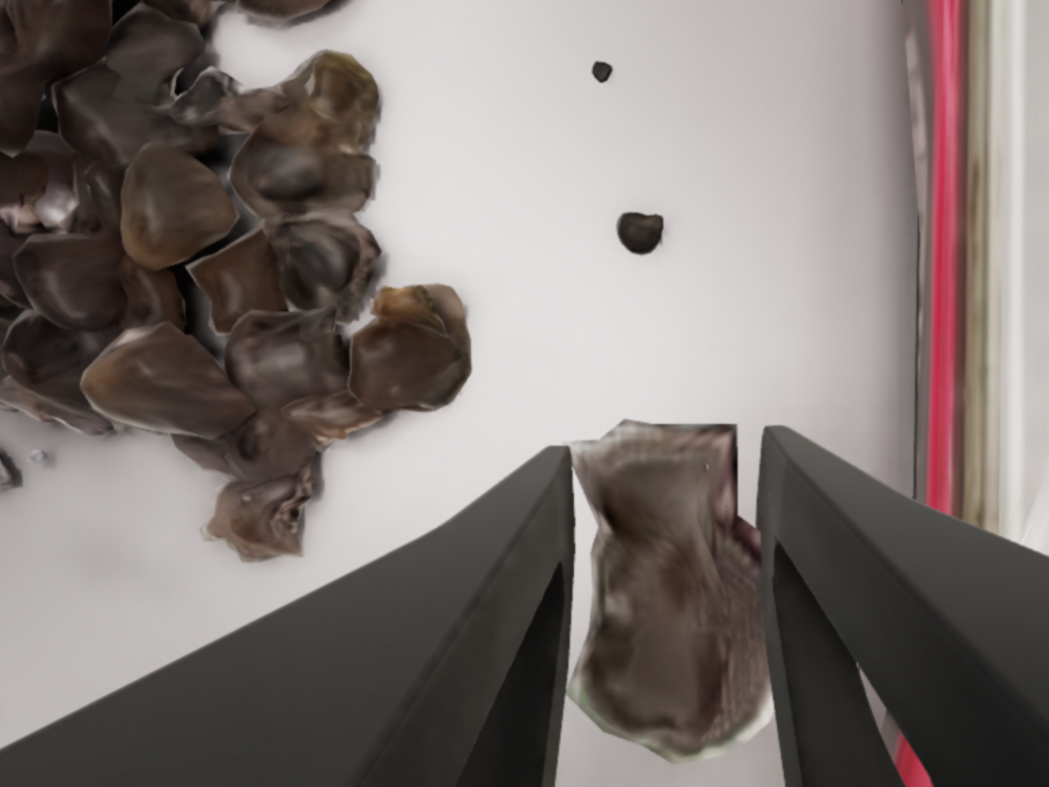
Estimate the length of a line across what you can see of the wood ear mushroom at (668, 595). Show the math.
Actual size ≈ 4.0 cm
Opposite edges: (665, 423), (671, 762)
Apparent size = √((671 - 665)² + (762 - 423)²) = 339 px
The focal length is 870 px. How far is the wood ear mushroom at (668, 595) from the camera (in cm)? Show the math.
Depth = focal length · actual size / apparent size = 870 · 4.0 / 339 = 10.3 cm
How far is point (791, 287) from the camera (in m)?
0.272
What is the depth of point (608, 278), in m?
0.271
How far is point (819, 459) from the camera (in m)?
0.082
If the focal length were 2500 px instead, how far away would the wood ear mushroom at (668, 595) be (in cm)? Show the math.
Depth = focal length · actual size / apparent size = 2500 · 4.0 / 339 = 29.5 cm
